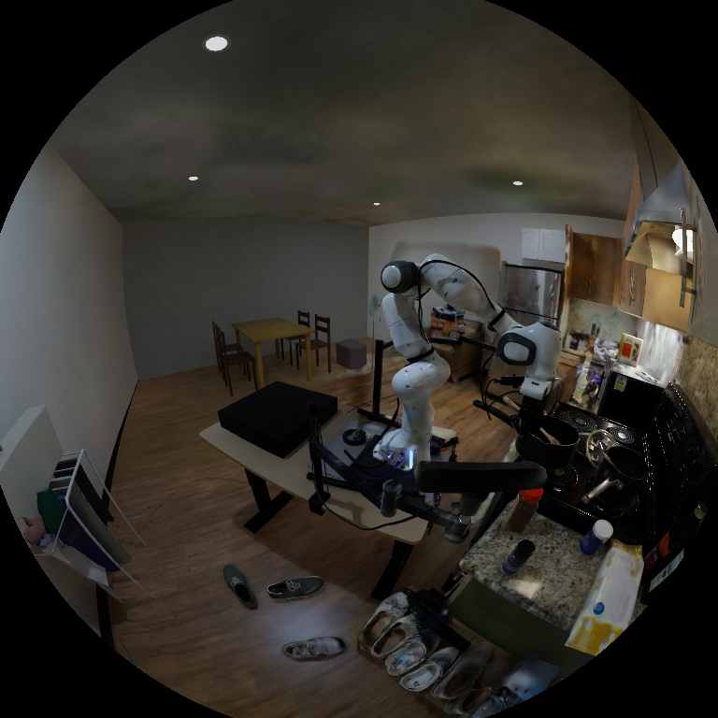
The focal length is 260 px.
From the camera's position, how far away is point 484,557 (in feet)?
1.484

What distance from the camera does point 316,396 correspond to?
51.39 inches

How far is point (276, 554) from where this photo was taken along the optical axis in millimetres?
1163

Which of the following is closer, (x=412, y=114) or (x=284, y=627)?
(x=284, y=627)

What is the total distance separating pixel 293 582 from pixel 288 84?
257.7 cm

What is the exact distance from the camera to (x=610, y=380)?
34.26 inches

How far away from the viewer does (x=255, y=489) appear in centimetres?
125.9

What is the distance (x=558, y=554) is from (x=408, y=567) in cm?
100.0

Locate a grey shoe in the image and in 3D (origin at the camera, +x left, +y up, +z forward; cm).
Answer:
(304, 590), at (27.1, -114.6, 92.1)

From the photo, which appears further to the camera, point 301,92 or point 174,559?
point 174,559

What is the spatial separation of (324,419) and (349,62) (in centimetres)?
179.1

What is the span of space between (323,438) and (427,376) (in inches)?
22.96

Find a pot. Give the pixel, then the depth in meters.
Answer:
(610, 492), 0.424 meters

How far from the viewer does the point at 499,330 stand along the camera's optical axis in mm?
715

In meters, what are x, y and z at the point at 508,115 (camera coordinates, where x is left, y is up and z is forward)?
(-0.902, 1.472, 0.902)

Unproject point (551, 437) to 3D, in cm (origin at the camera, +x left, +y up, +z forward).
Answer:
(-61.5, -25.3, 65.5)

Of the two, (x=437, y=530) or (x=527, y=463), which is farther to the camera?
(x=437, y=530)

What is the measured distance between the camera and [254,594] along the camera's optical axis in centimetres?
89.1

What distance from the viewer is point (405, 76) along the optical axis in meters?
0.751
